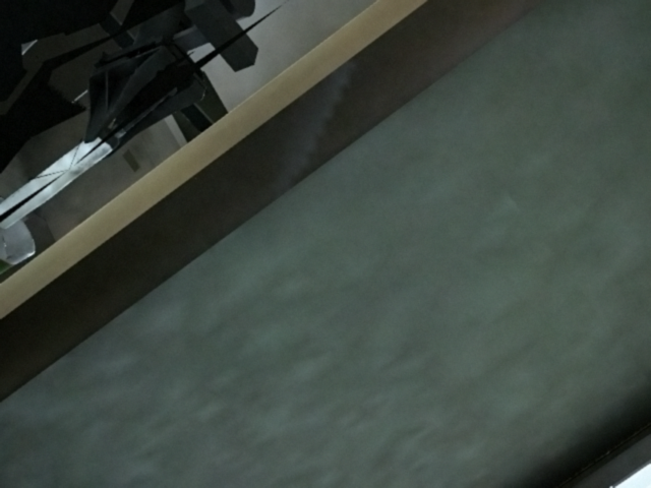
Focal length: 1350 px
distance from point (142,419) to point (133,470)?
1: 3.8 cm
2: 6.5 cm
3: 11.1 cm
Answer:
2
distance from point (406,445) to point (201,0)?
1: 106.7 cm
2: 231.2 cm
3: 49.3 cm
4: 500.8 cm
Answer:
3
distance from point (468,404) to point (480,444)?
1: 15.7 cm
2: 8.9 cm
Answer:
2
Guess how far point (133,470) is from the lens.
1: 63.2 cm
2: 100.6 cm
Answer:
2
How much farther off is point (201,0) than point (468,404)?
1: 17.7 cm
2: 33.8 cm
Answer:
1
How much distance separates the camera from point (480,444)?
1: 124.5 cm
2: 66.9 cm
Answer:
1
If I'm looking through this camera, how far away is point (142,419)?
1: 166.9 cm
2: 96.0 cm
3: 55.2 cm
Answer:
2
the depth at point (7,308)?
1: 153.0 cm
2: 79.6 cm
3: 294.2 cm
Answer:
2
